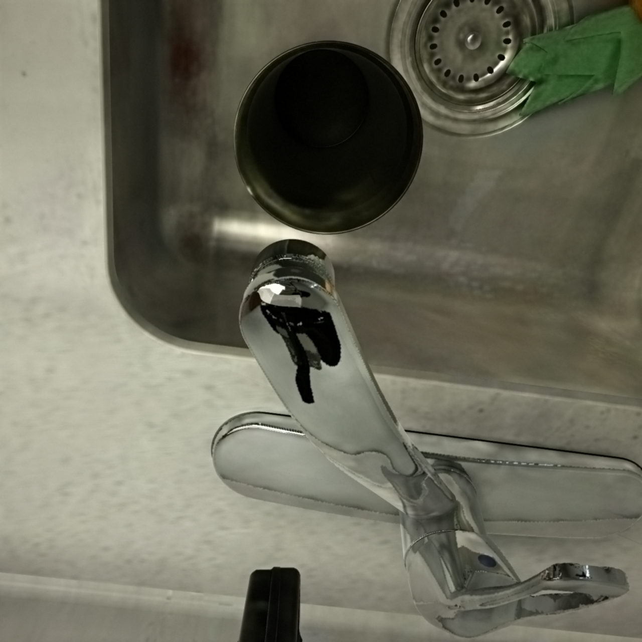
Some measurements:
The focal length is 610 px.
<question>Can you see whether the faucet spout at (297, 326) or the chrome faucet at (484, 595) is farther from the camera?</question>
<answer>chrome faucet</answer>
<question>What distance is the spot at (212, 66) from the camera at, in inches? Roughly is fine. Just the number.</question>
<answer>16</answer>
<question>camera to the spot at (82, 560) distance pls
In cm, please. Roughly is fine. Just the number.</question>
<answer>40</answer>
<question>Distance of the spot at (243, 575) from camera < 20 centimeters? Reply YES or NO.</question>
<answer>NO</answer>
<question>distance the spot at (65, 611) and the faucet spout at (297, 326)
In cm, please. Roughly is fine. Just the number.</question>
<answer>36</answer>
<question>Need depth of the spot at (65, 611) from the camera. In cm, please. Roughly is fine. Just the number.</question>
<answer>40</answer>
